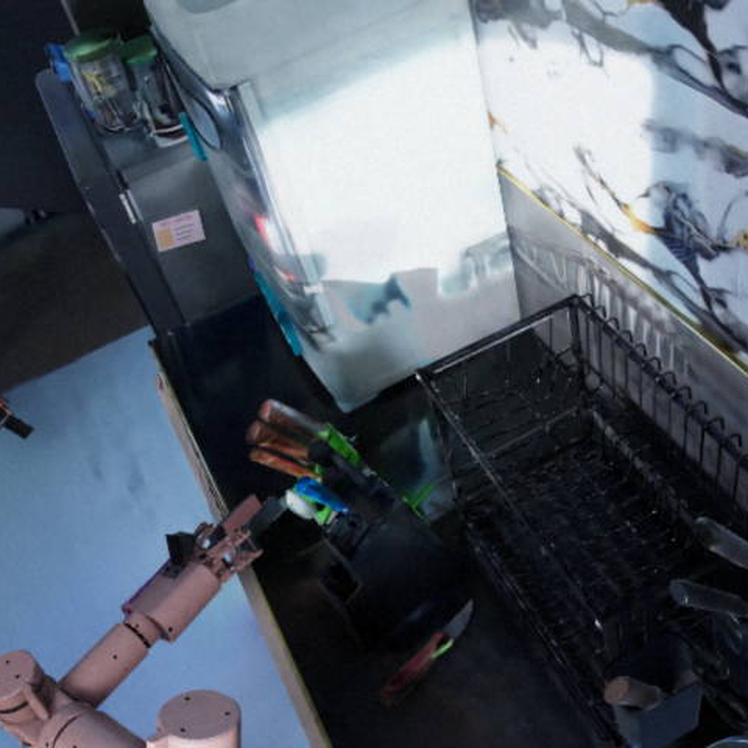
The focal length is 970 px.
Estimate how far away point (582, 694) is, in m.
1.092
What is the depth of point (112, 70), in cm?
160.5
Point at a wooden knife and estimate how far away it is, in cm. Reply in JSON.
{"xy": [256, 455], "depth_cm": 115.3}
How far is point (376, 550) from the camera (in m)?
1.143
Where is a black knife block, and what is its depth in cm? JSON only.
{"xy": [390, 585], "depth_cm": 119.3}
